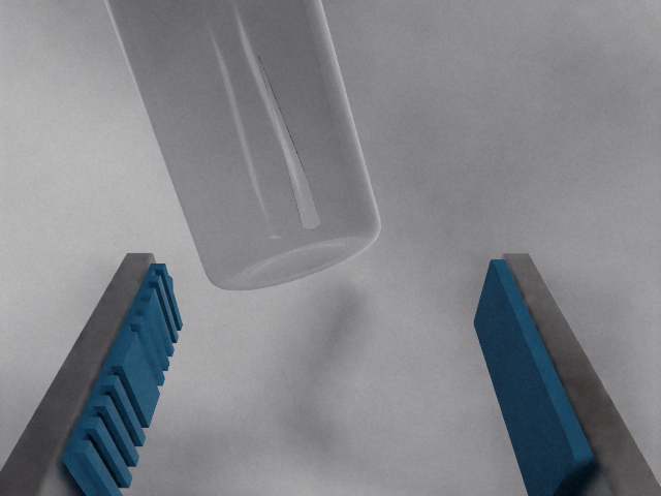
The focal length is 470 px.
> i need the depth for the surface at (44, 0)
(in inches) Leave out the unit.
7
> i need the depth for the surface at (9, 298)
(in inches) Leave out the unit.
9
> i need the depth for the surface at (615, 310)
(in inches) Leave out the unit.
7
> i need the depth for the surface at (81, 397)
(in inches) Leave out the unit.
3
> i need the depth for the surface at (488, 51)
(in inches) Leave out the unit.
7
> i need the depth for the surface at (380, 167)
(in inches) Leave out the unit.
7
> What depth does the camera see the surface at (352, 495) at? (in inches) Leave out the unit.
9
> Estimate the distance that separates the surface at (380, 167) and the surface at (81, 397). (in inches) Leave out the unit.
5
